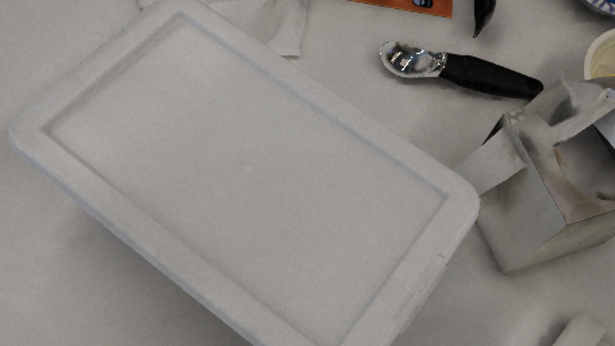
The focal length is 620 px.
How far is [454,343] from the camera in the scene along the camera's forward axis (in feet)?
1.840

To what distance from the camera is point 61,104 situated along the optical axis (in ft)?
1.620

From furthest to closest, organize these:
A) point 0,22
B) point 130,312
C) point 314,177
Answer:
point 0,22 > point 130,312 > point 314,177

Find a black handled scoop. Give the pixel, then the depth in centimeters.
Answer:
(425, 62), 68.3 centimeters

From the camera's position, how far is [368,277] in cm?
45.6

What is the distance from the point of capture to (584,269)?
60.6cm

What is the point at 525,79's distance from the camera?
2.238ft

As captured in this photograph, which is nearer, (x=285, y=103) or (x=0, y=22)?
(x=285, y=103)

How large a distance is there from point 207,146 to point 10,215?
224 mm

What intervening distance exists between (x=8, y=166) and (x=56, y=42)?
0.504 feet

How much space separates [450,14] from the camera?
0.740 m

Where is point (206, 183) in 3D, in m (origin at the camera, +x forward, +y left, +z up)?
(0.480, 0.078, -0.008)

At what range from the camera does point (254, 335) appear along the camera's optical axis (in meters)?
0.426

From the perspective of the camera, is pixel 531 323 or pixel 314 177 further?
pixel 531 323

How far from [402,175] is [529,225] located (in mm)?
125

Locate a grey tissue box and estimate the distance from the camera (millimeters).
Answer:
(571, 143), 576 millimeters

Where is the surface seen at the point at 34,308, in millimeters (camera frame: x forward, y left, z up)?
(542, 239, -119)

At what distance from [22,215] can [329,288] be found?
314 mm

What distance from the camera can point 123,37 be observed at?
53.0 centimetres
